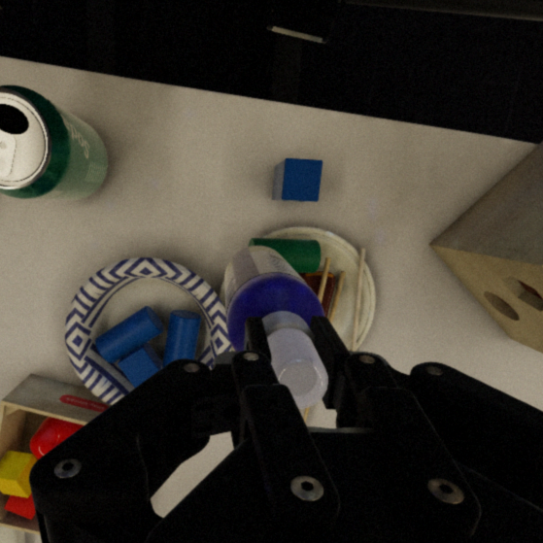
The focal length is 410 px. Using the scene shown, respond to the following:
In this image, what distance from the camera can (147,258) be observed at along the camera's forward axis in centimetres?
33.9

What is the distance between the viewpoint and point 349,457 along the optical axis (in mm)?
89

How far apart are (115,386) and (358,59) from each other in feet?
3.317

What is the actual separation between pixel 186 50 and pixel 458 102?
67.5 centimetres

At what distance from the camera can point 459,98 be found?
3.753 feet

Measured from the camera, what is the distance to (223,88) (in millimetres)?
1058

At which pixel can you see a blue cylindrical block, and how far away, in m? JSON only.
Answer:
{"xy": [115, 347], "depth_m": 0.348}

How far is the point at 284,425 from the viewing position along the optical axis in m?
0.088

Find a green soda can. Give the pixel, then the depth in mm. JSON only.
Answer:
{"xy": [41, 144], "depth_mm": 238}

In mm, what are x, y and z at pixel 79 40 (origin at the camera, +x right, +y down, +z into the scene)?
(-466, -536, 994)

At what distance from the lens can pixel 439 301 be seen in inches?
16.46

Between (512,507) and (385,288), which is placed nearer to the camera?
(512,507)

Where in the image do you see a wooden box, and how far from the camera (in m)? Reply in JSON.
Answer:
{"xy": [539, 219], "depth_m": 0.314}

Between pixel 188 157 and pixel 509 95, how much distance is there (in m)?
1.069

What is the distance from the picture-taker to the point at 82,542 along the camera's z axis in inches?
2.75

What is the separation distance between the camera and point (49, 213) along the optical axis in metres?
0.354

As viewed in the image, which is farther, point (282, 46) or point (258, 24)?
point (258, 24)

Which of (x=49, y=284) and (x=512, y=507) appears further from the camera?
(x=49, y=284)

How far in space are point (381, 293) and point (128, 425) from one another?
34.8 cm

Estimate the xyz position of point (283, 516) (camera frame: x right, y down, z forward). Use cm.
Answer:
(0.2, 4.3, 6.6)
